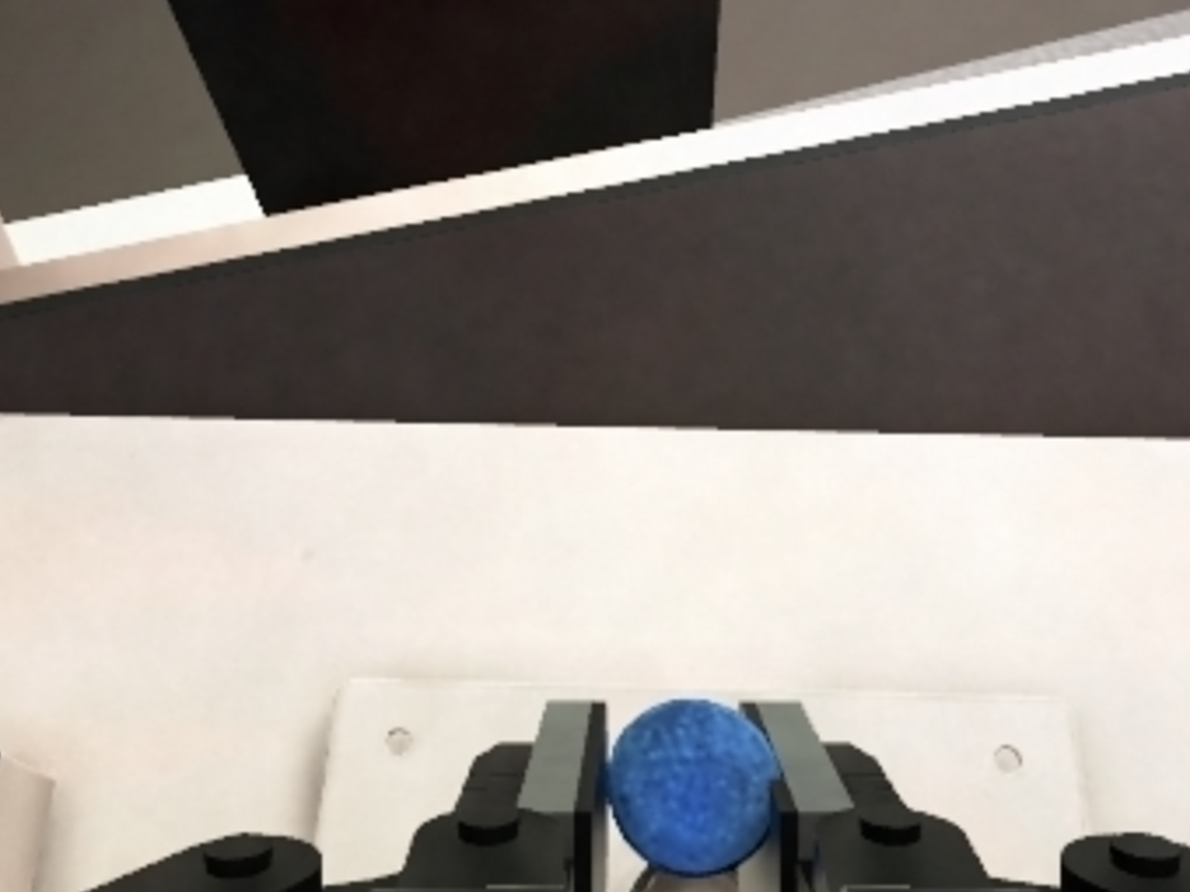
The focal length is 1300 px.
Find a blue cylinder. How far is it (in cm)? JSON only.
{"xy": [673, 757], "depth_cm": 11.8}
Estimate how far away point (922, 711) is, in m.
0.195
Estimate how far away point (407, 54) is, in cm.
34.6
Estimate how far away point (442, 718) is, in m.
0.195
